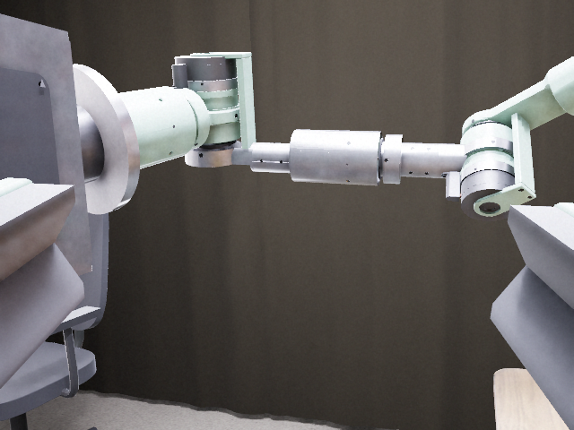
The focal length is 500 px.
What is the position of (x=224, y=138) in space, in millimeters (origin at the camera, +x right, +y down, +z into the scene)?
(-87, -107, 697)

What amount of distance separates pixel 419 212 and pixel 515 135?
4.295ft

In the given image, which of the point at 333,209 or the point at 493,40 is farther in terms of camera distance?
the point at 333,209

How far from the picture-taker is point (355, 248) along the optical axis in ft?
6.507

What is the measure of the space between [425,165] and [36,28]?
45.7 centimetres

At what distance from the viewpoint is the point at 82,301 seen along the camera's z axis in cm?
185.2

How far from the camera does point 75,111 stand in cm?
46.1

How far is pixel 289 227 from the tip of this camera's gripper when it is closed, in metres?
1.974

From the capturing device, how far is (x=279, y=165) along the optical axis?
27.51 inches

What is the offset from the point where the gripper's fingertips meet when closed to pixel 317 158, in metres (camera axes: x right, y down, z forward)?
(0.041, -0.079, 0.564)

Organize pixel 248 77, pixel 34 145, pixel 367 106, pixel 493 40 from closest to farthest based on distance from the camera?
pixel 34 145 < pixel 248 77 < pixel 493 40 < pixel 367 106

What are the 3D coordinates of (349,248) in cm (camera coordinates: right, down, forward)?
(24.8, 13.4, 199.0)

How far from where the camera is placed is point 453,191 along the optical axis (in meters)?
0.618

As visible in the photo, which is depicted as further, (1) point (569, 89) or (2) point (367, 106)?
(2) point (367, 106)

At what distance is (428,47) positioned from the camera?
1.792 m

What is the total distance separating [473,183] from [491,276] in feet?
4.514

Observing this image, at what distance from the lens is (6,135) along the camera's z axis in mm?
389

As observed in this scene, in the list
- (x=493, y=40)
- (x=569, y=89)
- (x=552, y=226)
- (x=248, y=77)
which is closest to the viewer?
(x=552, y=226)

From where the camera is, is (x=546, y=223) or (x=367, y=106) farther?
(x=367, y=106)

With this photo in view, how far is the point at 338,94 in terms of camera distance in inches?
75.56

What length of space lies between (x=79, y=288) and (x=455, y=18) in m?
1.912

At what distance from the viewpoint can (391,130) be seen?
1.890 m

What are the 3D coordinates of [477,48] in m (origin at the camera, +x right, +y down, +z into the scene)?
(0.670, -0.585, 1.755)

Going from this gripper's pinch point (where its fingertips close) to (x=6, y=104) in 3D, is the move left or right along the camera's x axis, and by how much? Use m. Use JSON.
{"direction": "left", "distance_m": 0.219}

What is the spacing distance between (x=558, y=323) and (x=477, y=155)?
1.918ft

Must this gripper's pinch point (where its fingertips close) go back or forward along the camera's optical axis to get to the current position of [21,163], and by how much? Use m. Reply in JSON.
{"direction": "forward", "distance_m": 0.302}

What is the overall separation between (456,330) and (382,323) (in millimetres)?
279
